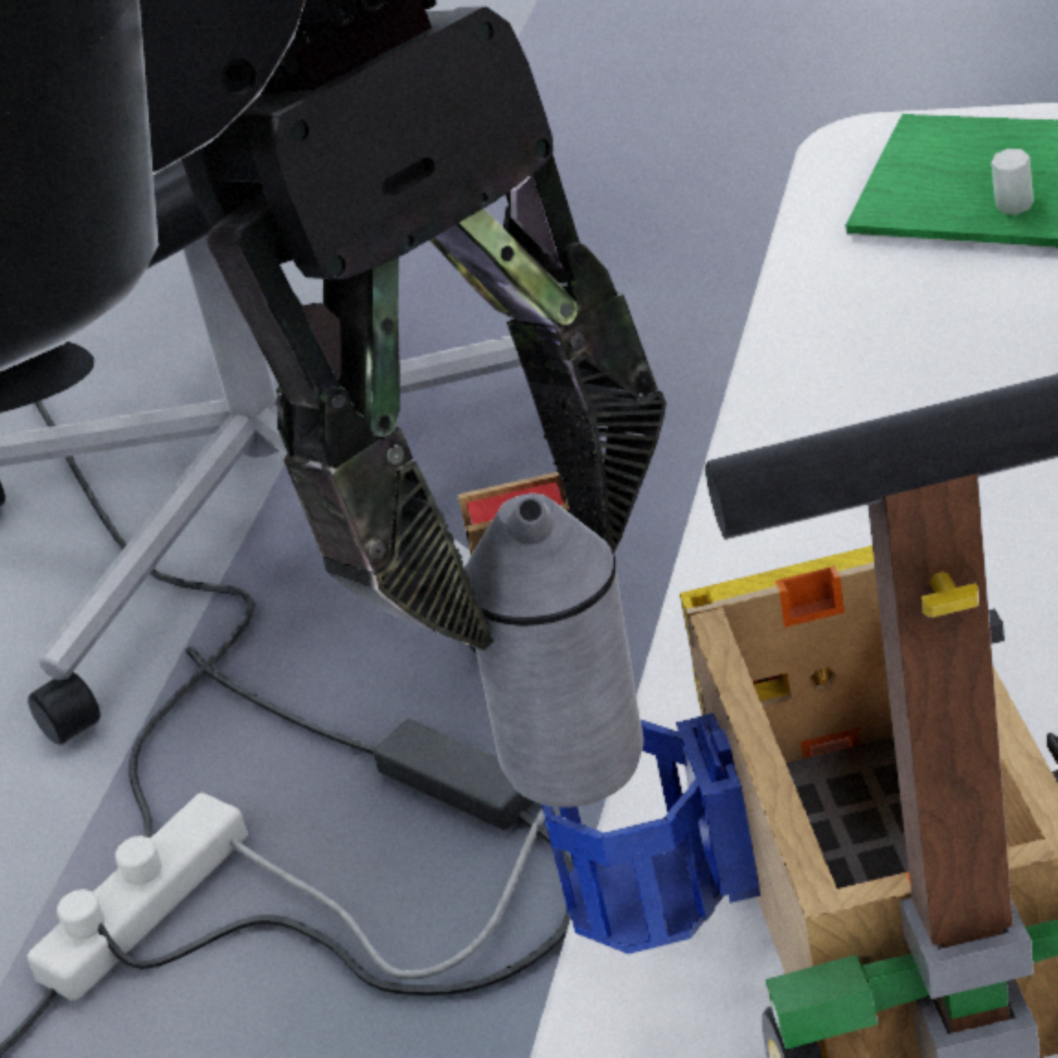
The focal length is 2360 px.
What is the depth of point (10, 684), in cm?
229.5
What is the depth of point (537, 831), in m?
1.973
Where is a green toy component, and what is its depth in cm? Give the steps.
Position in the image: (832, 987)
Edge pixels: (838, 958), (858, 1030)
Span in pixels = √((858 - 838)² + (1030 - 958)²) = 75 px
Real span ≈ 2.0 cm
Distance from the camera = focal length × real span / span in pixels = 2360 × 2.0 / 75 = 62.9 cm
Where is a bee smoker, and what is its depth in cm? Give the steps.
Position in the image: (562, 586)
Edge pixels: (525, 479), (577, 806)
Span in pixels = √((577 - 525)² + (806 - 479)²) = 331 px
Real span ≈ 10.0 cm
Distance from the camera = focal length × real span / span in pixels = 2360 × 10.0 / 331 = 71.3 cm
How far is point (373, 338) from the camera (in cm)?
62.3
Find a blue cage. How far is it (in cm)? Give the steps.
Position in the image: (680, 851)
Edge pixels: (554, 857), (745, 810)
Span in pixels = √((745 - 554)² + (857 - 810)²) = 197 px
Real span ≈ 6.3 cm
Distance from the camera = focal length × real span / span in pixels = 2360 × 6.3 / 197 = 75.5 cm
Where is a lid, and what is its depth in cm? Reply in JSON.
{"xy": [941, 168], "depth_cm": 114.3}
